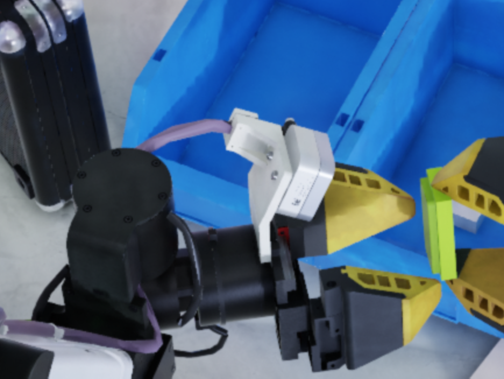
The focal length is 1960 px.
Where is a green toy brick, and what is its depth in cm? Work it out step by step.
Location: (445, 233)
Edge pixels: (434, 168), (442, 280)
Size in pixels = √((442 - 434)² + (280 - 168)²) = 112 px
Actual size ≈ 7.1 cm
Distance = focal length · actual size / size in pixels = 1960 · 7.1 / 112 = 124.2 cm
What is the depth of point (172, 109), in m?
1.417
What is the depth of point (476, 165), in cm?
114.4
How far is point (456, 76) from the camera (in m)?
1.500
